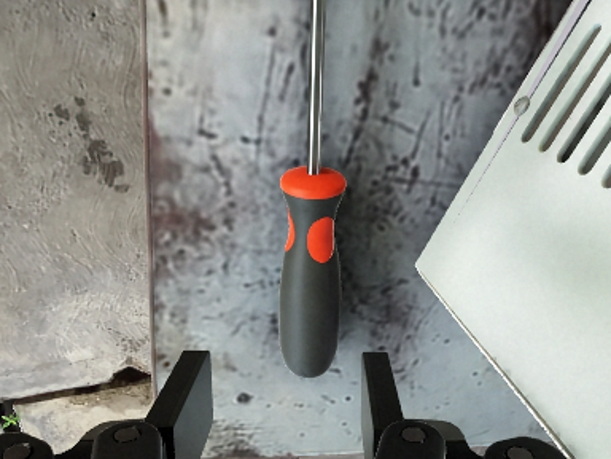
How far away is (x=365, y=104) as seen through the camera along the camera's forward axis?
261 mm

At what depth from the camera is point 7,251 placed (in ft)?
3.665

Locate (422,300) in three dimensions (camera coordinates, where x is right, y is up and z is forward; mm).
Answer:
(61, -37, 313)

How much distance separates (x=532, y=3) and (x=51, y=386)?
125.6 centimetres

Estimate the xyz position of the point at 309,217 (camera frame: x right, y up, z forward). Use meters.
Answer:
(0.002, 0.005, 0.250)

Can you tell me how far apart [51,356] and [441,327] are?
43.10 inches

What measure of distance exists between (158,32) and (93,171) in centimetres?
89.6

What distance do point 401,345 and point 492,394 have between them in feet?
0.245

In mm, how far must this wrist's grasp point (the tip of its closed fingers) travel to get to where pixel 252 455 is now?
215

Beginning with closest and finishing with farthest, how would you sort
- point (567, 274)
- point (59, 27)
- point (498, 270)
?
point (567, 274), point (498, 270), point (59, 27)

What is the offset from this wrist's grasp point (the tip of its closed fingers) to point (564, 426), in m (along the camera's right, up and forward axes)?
(0.080, -0.017, 0.013)

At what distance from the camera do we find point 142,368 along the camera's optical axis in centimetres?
127.4

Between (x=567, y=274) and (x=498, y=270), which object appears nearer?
(x=567, y=274)

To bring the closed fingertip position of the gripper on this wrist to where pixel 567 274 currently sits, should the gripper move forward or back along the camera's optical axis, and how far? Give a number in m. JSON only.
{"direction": "forward", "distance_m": 0.031}

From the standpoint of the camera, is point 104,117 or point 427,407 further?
point 104,117

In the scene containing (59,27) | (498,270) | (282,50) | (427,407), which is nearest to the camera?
(498,270)

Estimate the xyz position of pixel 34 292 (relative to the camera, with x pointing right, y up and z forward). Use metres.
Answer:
(-0.513, -0.119, 1.161)

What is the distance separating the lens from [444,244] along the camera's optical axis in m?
0.260

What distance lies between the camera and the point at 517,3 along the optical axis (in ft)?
0.827

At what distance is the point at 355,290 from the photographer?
0.999 ft

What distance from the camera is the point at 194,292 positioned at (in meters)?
0.290

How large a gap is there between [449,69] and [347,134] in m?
0.052

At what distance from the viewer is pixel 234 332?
0.306 m

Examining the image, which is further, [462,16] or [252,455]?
[252,455]

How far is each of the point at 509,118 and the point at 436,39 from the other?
4.6cm

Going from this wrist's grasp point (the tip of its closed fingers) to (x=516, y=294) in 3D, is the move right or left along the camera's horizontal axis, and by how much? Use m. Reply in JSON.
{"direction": "right", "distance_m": 0.079}

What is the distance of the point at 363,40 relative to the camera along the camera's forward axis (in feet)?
0.817
